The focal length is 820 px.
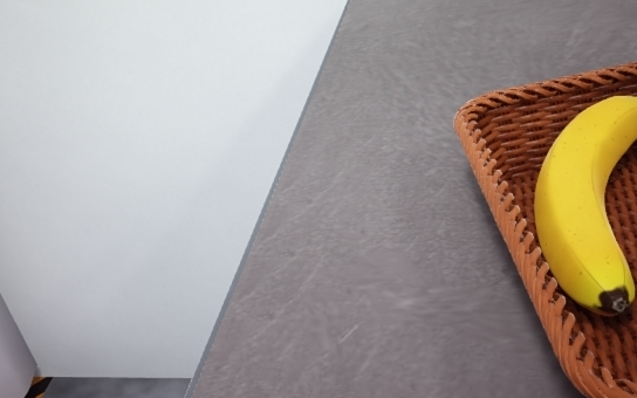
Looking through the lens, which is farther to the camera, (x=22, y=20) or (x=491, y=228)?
(x=22, y=20)

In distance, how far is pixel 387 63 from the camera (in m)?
0.798

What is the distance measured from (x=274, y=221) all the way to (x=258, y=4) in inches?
23.15

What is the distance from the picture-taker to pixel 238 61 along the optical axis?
1.173m

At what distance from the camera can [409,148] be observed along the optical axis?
65.6 cm

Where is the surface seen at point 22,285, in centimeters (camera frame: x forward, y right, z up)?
(152.6, -56.0, -16.3)

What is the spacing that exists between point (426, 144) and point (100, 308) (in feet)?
3.383

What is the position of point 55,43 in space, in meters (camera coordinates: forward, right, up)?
(1.211, -0.394, 0.233)

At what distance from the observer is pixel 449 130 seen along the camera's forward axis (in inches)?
26.27

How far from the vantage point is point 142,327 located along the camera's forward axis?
1531 mm

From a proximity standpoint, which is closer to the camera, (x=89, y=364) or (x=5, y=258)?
(x=5, y=258)

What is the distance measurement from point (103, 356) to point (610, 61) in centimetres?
119.7

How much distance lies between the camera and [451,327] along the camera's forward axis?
18.78 inches

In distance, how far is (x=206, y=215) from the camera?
1.347 m

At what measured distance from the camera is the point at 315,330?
1.629 ft

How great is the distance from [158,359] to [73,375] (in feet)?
0.694

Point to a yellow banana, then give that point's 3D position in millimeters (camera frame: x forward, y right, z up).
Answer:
(573,173), at (500, 154, 15)

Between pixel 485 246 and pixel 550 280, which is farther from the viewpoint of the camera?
pixel 485 246
